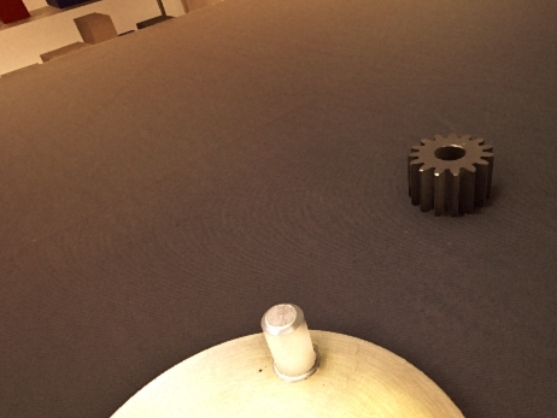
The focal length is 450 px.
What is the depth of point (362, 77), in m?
0.391
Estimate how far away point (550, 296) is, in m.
0.181
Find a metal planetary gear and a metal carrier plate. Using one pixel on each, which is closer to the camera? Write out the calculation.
Metal planetary gear: at (467, 183), depth ≈ 21.8 cm
Metal carrier plate: at (347, 390), depth ≈ 15.4 cm
Comparison: 15.4 < 21.8
Closer: metal carrier plate
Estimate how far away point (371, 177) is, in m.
0.268
